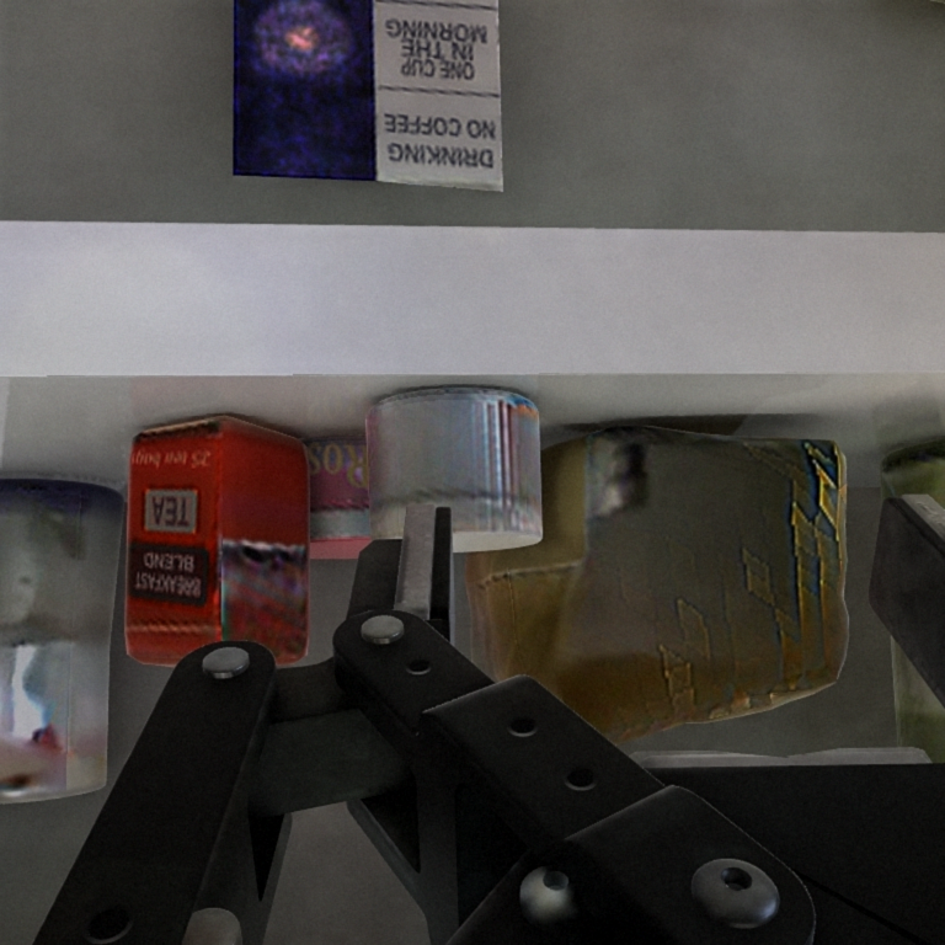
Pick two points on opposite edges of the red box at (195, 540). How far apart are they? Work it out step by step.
Physical size: about 5.1 cm
Opposite edges: (127, 540), (309, 540)
Size in the image = 309 - 127 = 182 px
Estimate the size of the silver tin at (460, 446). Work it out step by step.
Physical size: about 4.6 cm
Opposite edges: (366, 450), (540, 444)
Size in the image = sqrt((540 - 366)^2 + (450 - 444)^2) = 174 px
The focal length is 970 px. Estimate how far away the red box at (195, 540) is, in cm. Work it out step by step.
Depth = focal length * physical size / size in the image = 970 * 5.1 / 182 = 27.2 cm
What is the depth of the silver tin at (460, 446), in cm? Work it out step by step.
Depth = focal length * physical size / size in the image = 970 * 4.6 / 174 = 25.6 cm
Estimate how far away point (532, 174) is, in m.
0.473
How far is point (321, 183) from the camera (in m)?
0.460
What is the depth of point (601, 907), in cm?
7.7
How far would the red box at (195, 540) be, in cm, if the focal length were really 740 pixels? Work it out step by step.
Depth = focal length * physical size / size in the image = 740 * 5.1 / 182 = 20.7 cm
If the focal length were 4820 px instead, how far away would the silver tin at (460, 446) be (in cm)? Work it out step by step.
Depth = focal length * physical size / size in the image = 4820 * 4.6 / 174 = 127.4 cm
